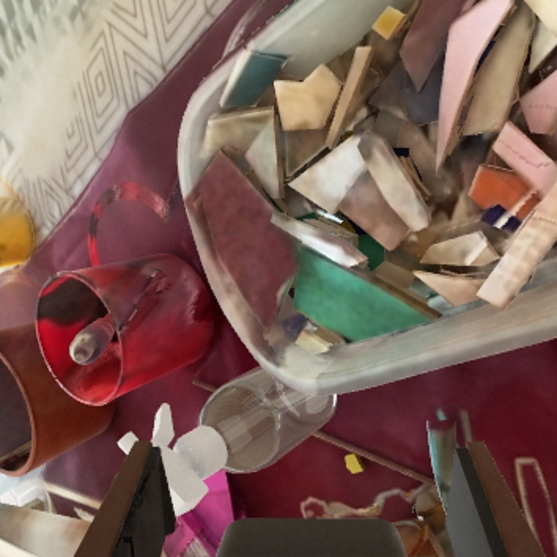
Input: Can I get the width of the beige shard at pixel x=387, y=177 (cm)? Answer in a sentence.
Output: Edge to edge, the beige shard at pixel x=387, y=177 spans 1.6 cm.
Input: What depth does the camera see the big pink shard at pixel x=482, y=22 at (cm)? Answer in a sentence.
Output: From where the picture was taken, the big pink shard at pixel x=482, y=22 is about 27.2 cm away.
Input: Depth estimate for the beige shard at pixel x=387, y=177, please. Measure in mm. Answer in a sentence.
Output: The range from the camera to the beige shard at pixel x=387, y=177 is 313 mm.
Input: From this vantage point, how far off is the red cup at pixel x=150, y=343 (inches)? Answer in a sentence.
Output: The red cup at pixel x=150, y=343 appears at a camera distance of 16.0 in.
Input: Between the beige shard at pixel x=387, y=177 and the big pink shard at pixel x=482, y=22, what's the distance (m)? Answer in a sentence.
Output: The distance of the beige shard at pixel x=387, y=177 from the big pink shard at pixel x=482, y=22 is about 0.083 m.
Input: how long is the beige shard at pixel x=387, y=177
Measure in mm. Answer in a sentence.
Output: The maximum extent of the beige shard at pixel x=387, y=177 is roughly 59 mm.
